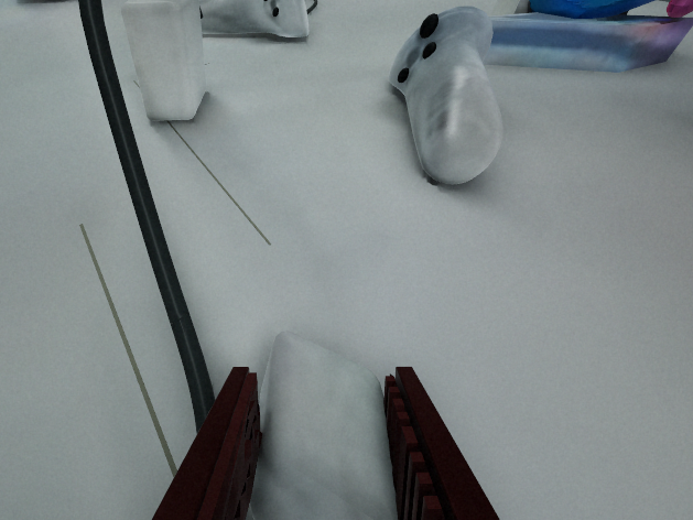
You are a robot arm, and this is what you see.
Question: the depth at the white power adapter at (160, 56), in centimeters? Answer in a sentence.
Answer: In this image, the depth of the white power adapter at (160, 56) is roughly 18.2 centimeters.

Question: Depth difference? the white game controller at (459, 99) vs. the thick dark cable at (112, 110). Measure in centimeters. Answer in a sentence.
Answer: The additional distance from the camera to the white game controller at (459, 99), beyond the thick dark cable at (112, 110), is 6.8 centimeters.

Question: How far is the thin olive-grey strip at (160, 430) from me, looking through this camera, in centimeters? Answer in a sentence.
Answer: From where the picture was taken, the thin olive-grey strip at (160, 430) is about 9.3 centimeters away.

Question: Distance of the surface at (190, 207) from the lens, in centimeters? Answer in a sentence.
Answer: The distance between the lens and the surface at (190, 207) is 15.8 centimeters.

